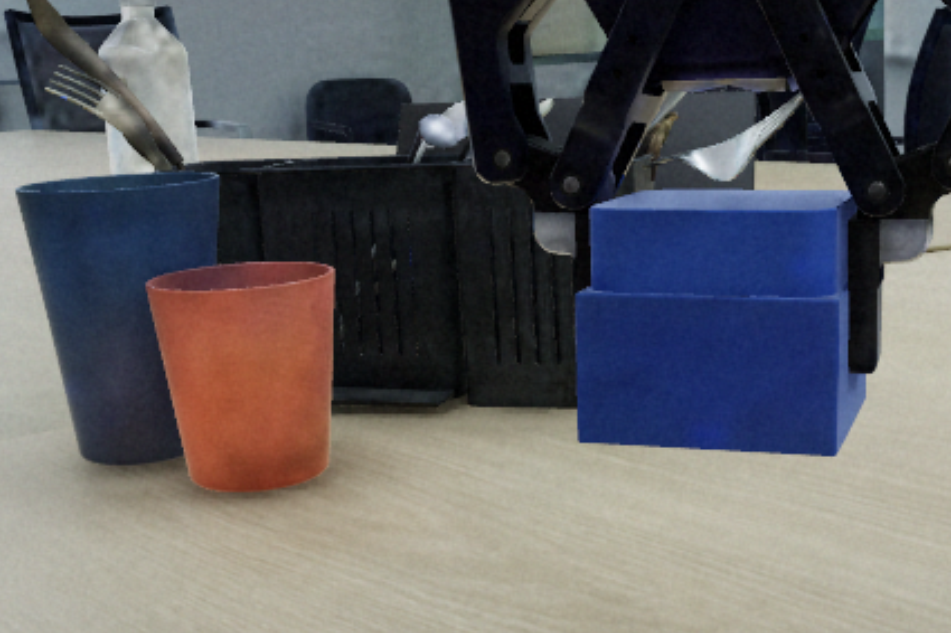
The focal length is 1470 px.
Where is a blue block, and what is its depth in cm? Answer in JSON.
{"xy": [656, 352], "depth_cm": 34.8}
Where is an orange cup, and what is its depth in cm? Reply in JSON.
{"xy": [249, 385], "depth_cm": 57.4}
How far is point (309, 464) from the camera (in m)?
0.597
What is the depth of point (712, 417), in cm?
34.7
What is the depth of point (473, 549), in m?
0.515
